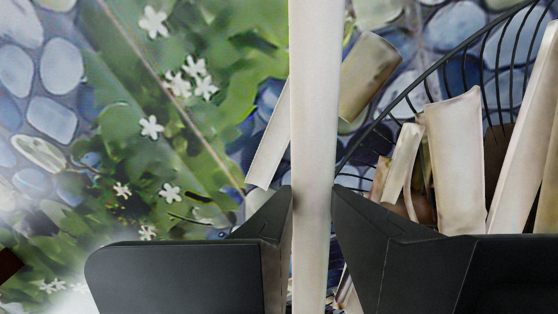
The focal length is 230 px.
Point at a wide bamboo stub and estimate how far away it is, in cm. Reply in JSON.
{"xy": [364, 83], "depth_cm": 17.6}
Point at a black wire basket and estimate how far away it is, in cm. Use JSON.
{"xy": [465, 44], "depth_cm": 12.0}
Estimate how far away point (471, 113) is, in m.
0.143
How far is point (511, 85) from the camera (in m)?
0.157
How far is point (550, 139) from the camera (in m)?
0.150
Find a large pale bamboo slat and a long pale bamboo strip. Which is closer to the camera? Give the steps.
Large pale bamboo slat: pixel (450, 123), depth ≈ 14.5 cm
Long pale bamboo strip: pixel (315, 112), depth ≈ 8.8 cm
Comparison: 8.8 < 14.5
Answer: long pale bamboo strip
